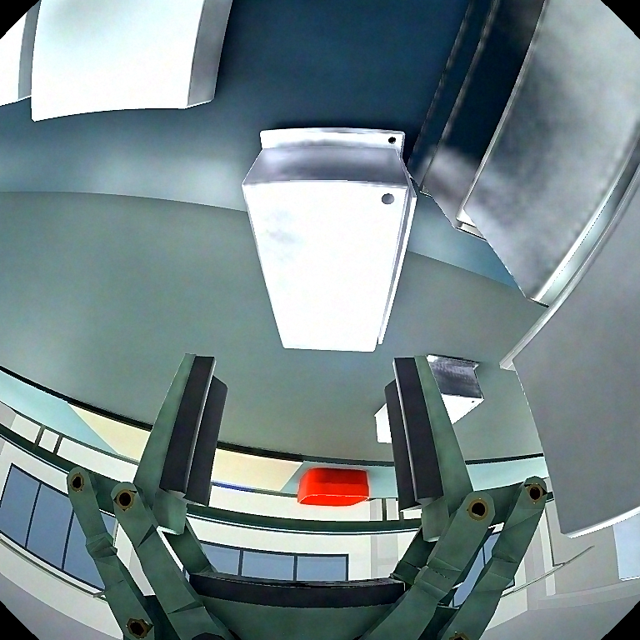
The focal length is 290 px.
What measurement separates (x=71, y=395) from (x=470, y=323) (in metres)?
0.52

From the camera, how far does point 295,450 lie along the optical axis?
0.38 m

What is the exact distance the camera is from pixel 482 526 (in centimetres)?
5.2

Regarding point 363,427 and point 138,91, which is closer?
point 138,91

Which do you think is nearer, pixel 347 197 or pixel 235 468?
pixel 347 197

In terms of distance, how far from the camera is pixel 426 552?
69 mm

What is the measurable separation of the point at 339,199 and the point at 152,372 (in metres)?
0.25

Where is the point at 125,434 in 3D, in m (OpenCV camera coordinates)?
(-0.316, 0.186, 0.379)

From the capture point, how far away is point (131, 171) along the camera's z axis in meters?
0.10

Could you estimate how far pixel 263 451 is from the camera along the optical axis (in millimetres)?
384

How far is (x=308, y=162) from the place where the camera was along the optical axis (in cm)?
8.7

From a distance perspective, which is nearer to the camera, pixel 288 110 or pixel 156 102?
pixel 156 102

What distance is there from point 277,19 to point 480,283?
6.83 inches

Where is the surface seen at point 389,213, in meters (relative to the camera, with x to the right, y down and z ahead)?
(0.022, -0.033, 0.086)

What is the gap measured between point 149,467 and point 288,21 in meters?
0.15

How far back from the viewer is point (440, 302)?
0.17m

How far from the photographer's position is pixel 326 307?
128 millimetres
